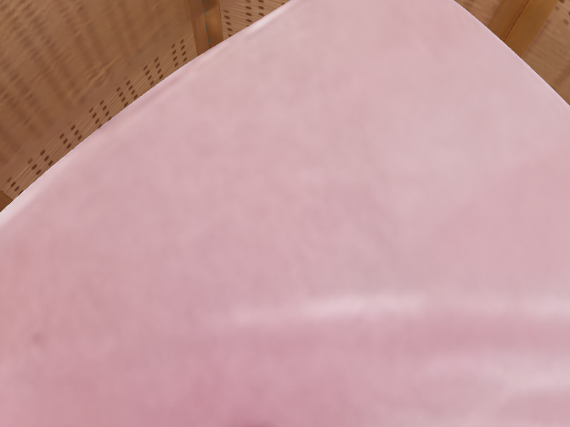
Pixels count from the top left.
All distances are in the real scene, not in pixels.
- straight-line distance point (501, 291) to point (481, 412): 6.8 cm
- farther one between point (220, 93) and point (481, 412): Point (220, 93)
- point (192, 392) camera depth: 25.3 cm
